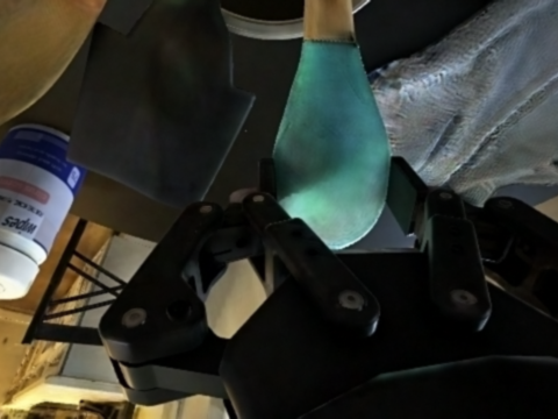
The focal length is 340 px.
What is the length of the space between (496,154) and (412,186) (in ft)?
1.336

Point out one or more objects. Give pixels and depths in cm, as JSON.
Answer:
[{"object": "wipes canister", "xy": [22, 210], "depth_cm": 39.7}, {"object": "black chair", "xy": [66, 335], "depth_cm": 98.3}, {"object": "black turner", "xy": [172, 144], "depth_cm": 19.5}]

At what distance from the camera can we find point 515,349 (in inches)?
2.90

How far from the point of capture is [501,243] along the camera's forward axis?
122mm

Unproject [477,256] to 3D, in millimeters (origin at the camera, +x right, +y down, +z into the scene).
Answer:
(51, 12, 89)

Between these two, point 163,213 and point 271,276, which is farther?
point 163,213

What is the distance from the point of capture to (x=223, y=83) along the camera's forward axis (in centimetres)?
19.0

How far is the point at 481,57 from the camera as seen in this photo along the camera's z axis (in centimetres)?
34.0

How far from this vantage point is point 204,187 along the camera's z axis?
211 mm

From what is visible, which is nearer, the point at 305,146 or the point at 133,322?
the point at 133,322

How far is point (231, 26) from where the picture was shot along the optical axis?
0.622 ft

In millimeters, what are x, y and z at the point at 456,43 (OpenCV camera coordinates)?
(170, -159, 331)

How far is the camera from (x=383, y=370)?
6.9 cm

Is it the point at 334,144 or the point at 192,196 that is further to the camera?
the point at 192,196

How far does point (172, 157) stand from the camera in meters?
0.198

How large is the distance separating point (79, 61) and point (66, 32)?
0.938ft

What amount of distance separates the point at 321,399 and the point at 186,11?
18.4cm

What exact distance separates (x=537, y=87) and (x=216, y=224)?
1.375ft
